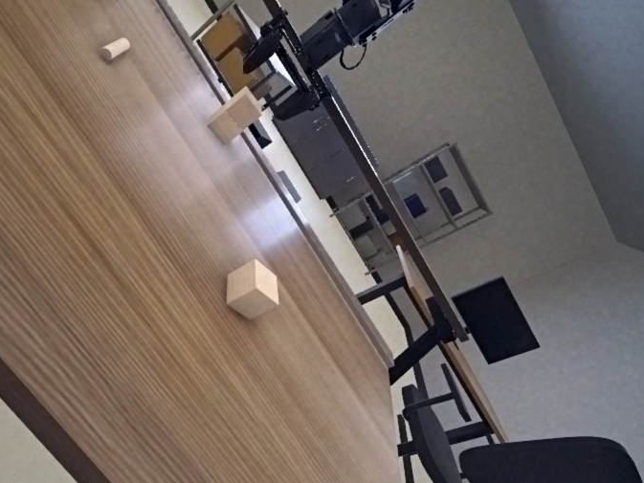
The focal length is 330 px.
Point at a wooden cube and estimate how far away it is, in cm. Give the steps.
Pixel: (243, 117)
Edge pixels: (233, 95), (254, 121)
Apparent span = √((254 - 233)² + (121 - 95)²) = 33 px
Physical span ≈ 3.9 cm
Distance = focal length × physical span / apparent span = 330 × 3.9 / 33 = 39.0 cm
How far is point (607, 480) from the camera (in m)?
1.180
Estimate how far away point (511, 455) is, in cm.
123.4
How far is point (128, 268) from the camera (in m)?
0.182
